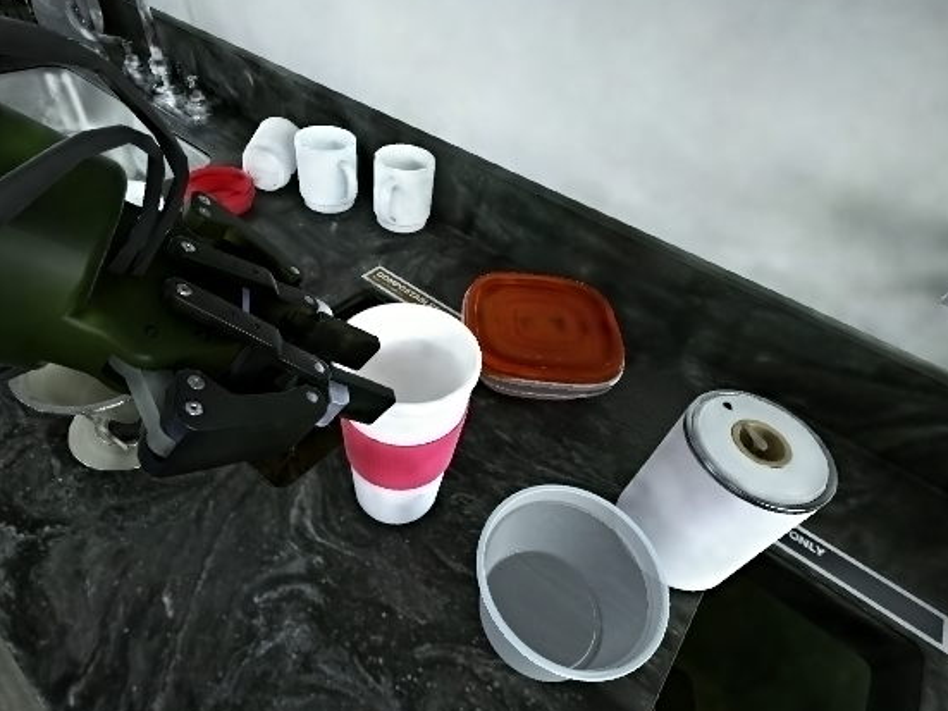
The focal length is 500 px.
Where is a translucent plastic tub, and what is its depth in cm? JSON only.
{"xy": [553, 589], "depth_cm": 36.9}
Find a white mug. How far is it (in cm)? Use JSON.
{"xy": [410, 188], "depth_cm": 62.4}
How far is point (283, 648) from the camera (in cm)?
32.8
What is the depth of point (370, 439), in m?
0.300
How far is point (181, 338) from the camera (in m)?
0.165
